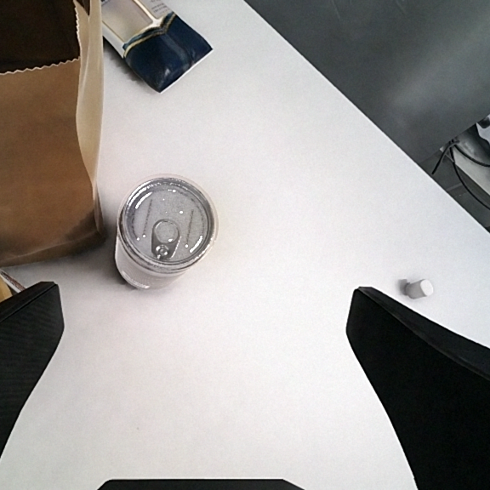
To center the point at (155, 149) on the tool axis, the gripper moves 58 mm to the left and 12 mm up.
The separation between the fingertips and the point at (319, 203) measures 345 mm.
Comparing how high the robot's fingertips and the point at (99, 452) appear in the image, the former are higher.
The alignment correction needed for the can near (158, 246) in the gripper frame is 33 mm to the left and 27 mm down.
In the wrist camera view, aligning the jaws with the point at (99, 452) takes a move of 94 mm to the left and 218 mm down.
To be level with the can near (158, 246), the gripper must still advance 112 mm.
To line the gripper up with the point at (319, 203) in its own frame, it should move 141 mm to the right and 57 mm down.
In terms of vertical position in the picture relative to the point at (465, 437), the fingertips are further up.
